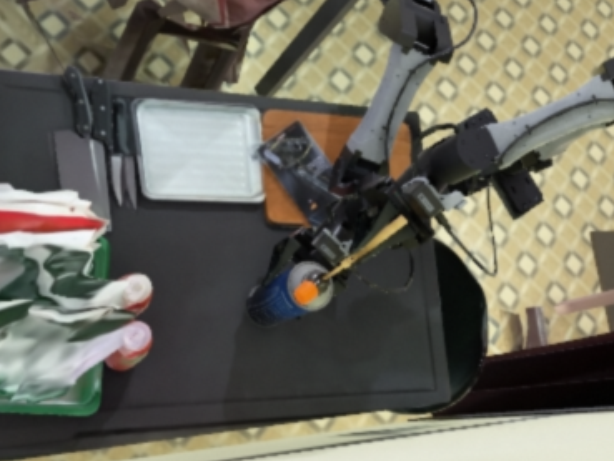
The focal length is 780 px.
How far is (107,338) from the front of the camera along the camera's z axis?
1.019 m

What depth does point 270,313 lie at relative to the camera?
114.7 cm

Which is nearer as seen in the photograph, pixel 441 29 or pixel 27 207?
pixel 27 207

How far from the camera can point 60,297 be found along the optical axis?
3.366ft

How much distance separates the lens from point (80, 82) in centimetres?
118.4

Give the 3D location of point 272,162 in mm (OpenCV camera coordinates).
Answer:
(-57, -112, 1279)

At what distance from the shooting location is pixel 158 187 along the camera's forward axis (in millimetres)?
1208

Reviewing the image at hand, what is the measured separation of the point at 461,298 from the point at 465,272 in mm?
69

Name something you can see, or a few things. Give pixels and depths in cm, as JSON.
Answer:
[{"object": "rectangular tray", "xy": [172, 160], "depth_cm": 122.7}, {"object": "brass torch nozzle", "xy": [318, 278], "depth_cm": 103.3}, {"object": "crumpled packets", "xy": [14, 295], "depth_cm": 100.2}, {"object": "steel cleaver", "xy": [94, 188], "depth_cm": 116.5}]

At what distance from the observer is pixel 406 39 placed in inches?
44.96

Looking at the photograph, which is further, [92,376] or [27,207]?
[92,376]

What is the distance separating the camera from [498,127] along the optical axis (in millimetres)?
1086

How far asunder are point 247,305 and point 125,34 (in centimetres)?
72.5

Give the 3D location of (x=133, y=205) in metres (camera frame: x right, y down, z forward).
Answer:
(-0.264, -0.038, 1.184)

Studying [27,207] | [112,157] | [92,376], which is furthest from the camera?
[112,157]

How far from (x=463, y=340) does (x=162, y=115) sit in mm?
867

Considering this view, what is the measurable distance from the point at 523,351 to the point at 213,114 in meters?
0.841

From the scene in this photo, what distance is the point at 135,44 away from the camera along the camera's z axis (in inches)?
63.28
